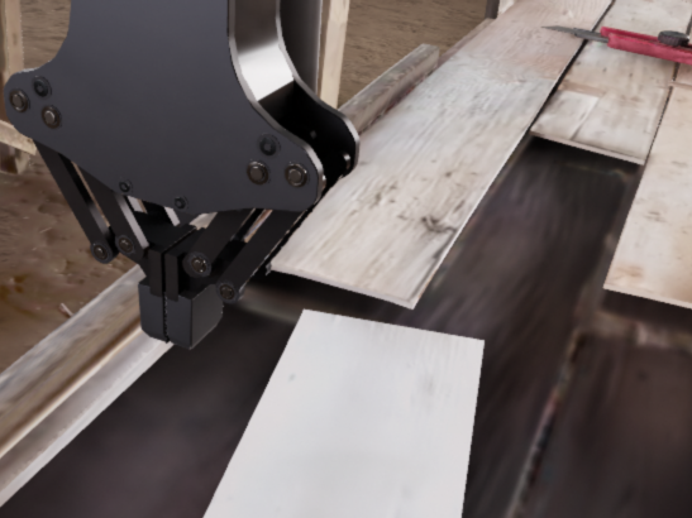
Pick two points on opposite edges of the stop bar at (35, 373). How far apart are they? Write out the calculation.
Actual size ≈ 2.0 cm
Endpoints: (20, 357), (60, 402)
Size in the image = √((60 - 20)² + (402 - 357)²) = 60 px
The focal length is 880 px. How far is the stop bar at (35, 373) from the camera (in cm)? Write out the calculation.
Depth = focal length · actual size / size in the image = 880 · 2.0 / 60 = 29.3 cm
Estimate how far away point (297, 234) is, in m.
0.395
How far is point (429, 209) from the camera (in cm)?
42.3
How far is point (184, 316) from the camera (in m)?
0.244
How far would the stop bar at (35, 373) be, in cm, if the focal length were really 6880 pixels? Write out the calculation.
Depth = focal length · actual size / size in the image = 6880 · 2.0 / 60 = 229.3 cm
